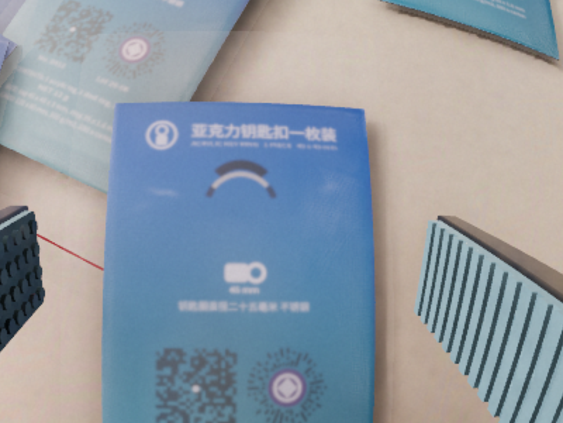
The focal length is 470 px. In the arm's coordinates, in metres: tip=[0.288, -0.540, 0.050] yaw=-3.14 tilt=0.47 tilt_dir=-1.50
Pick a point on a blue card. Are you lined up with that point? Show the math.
Blue card: pixel (252, 329)
Spot straight below the gripper: (234, 255)
Offset right in the picture ≈ 0.006 m
Offset up in the picture ≈ -0.021 m
Picture right, in the arm's axes = (cos(yaw), sin(yaw)) = (cos(-3.14), sin(-3.14)) = (-1.000, -0.002)
Picture up, in the arm's axes = (-sin(yaw), cos(yaw)) = (0.002, -1.000)
Move = offset right · picture right + offset up · picture up = 0.006 · (-1.000, -0.002) + (-0.021) · (0.002, -1.000) = (-0.006, 0.021) m
Goal = tip + move = (0.288, -0.540) + (-0.006, 0.021) = (0.282, -0.519) m
Distance to move = √((-0.006)² + 0.021²) = 0.022 m
Lined up (within 0.02 m)? 0.022 ≥ 0.02, so no
